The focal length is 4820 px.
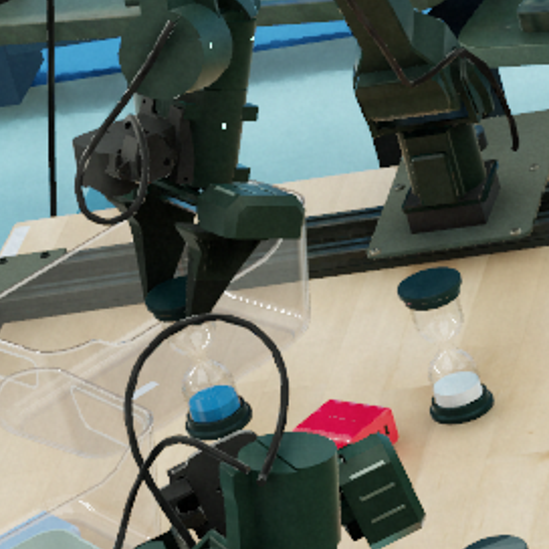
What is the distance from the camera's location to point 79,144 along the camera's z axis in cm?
309.6

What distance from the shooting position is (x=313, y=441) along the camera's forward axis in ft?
9.039

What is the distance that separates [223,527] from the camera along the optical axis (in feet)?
9.241

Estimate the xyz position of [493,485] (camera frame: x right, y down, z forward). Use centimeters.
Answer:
(14.9, 14.3, 327.2)

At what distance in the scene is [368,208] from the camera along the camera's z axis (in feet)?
12.044

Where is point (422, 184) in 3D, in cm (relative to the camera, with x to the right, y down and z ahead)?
(11.0, -6.7, 357.5)

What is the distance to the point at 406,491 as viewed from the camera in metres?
2.859

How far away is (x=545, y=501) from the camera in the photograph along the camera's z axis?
3.233 m

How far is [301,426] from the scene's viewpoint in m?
3.359

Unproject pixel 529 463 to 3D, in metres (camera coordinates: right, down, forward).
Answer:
(0.174, 0.129, 3.287)

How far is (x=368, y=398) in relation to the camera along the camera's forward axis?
3.434 metres

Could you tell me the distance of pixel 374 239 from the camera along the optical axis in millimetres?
3611
